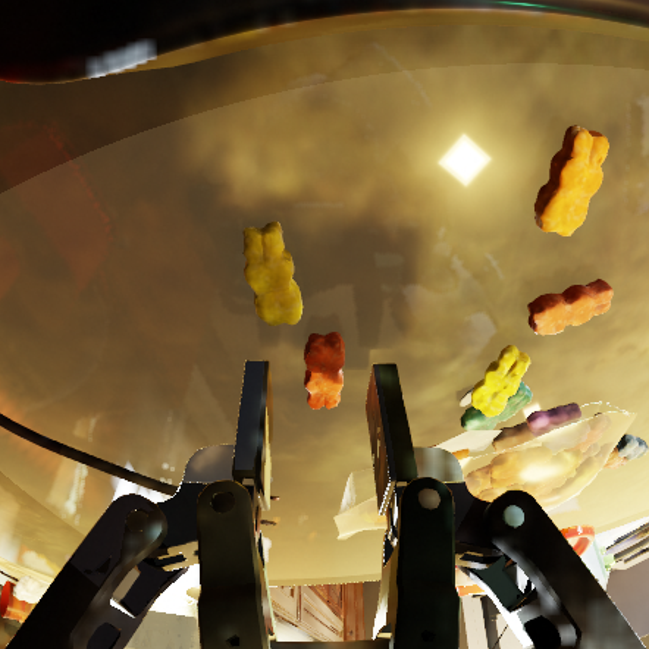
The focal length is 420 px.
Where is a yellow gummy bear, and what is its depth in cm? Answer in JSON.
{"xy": [278, 298], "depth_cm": 10.9}
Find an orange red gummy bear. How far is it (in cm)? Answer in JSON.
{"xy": [325, 370], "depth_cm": 12.6}
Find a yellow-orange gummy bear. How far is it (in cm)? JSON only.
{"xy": [557, 201], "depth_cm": 8.8}
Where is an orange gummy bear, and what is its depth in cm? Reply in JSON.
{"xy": [592, 304], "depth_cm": 10.8}
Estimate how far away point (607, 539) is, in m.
0.520
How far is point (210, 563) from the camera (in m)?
0.071
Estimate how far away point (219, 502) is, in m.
0.081
